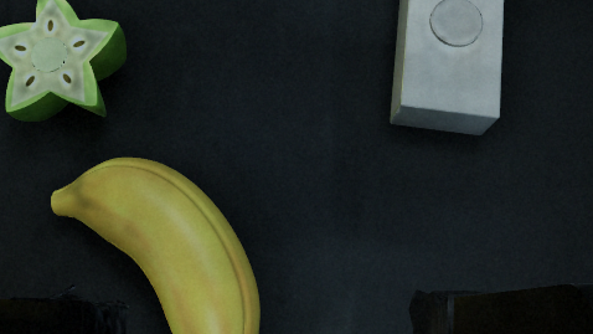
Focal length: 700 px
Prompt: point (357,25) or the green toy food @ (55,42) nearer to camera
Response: The green toy food @ (55,42).

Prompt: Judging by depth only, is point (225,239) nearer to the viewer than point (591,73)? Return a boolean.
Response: True

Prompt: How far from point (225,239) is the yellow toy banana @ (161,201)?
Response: 2.4 centimetres.

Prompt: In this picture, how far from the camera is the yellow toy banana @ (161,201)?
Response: 22.5 centimetres.

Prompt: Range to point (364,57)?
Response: 28.0 centimetres.

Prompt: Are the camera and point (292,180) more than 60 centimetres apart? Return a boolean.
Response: False

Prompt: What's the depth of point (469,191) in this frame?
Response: 26.7 centimetres.

